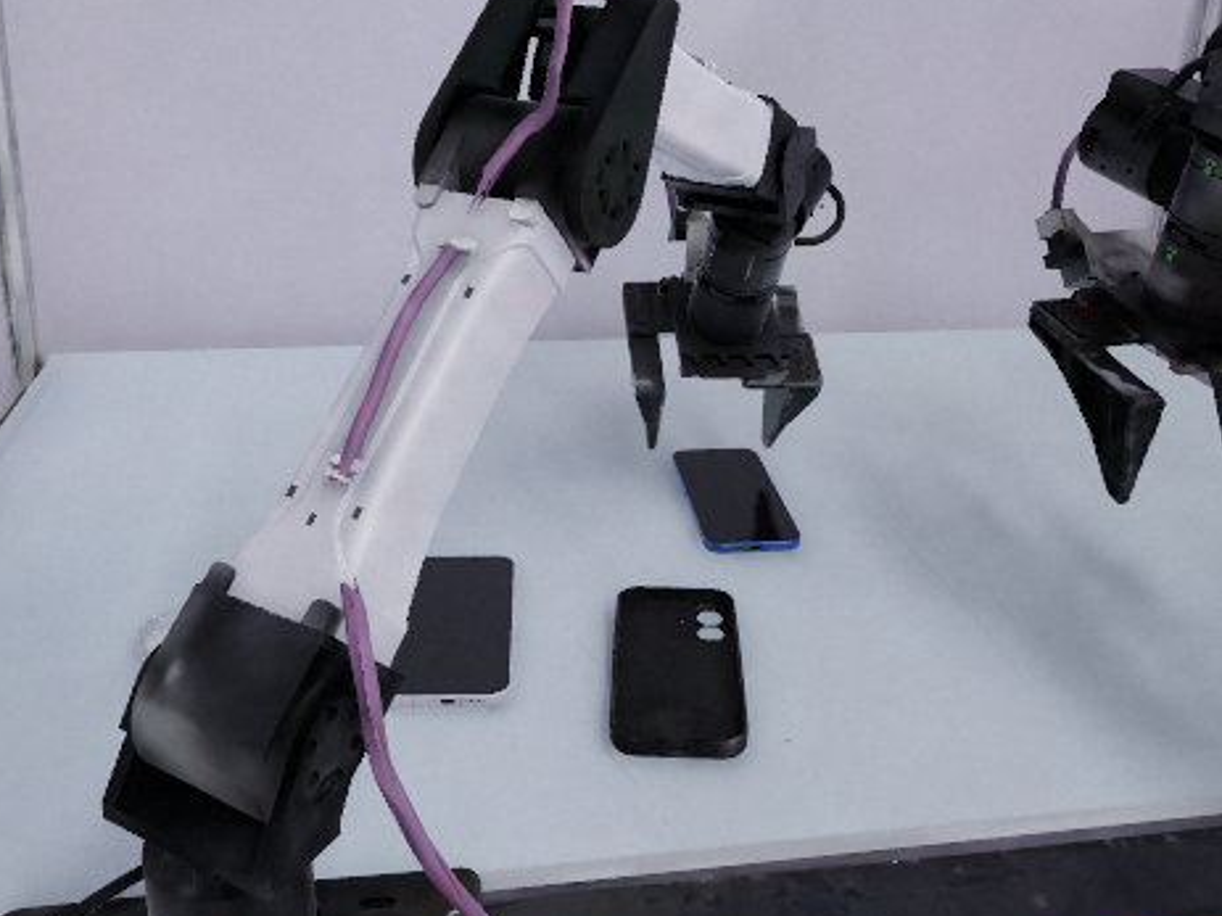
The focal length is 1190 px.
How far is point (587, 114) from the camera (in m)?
0.521
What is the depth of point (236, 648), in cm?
44.2
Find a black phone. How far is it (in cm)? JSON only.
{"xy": [727, 492], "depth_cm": 91.2}
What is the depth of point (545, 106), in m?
0.515
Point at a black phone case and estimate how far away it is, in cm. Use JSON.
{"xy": [671, 669], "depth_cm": 70.9}
